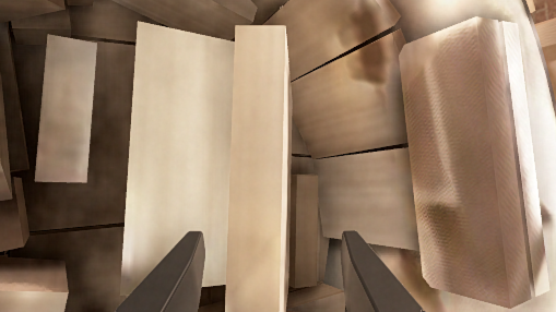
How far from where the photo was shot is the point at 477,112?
153 millimetres

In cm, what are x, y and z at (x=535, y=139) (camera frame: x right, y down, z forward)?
(11.3, -0.7, 17.4)

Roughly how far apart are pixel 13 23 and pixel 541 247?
9.69 inches

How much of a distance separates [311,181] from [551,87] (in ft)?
0.426

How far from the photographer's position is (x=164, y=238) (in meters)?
0.157

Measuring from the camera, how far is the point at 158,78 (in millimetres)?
160

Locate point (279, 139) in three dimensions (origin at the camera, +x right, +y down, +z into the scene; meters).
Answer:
(0.000, -0.006, 0.130)

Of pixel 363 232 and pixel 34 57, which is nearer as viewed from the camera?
pixel 34 57

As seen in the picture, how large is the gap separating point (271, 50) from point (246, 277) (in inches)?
2.92

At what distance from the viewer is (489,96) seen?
0.151 m

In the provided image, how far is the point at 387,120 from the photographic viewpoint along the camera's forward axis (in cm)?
21.2

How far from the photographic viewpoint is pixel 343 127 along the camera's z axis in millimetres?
234

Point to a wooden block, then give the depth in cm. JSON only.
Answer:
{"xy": [267, 92], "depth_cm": 13.1}

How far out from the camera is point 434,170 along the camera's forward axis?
173 millimetres

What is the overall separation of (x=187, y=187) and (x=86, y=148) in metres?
0.049

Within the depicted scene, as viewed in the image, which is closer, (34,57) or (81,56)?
(81,56)

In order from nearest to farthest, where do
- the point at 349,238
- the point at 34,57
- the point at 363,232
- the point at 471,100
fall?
the point at 349,238 < the point at 471,100 < the point at 34,57 < the point at 363,232

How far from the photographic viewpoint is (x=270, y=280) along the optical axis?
0.415ft
